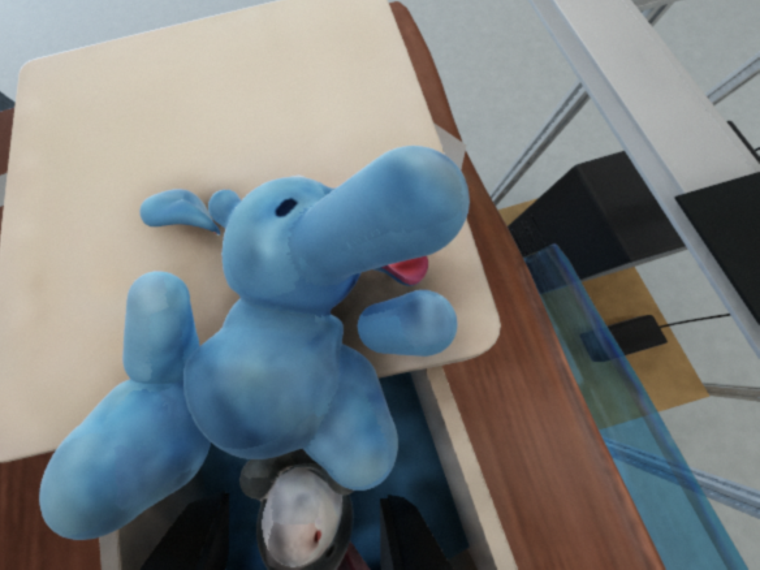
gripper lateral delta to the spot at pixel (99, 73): Left by 8.4 cm.
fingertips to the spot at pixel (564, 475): 13.6 cm.
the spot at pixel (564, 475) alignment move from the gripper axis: Right by 12.5 cm and down by 1.6 cm.
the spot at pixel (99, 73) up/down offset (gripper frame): Up by 16.6 cm.
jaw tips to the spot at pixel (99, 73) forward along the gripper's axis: 0.9 cm.
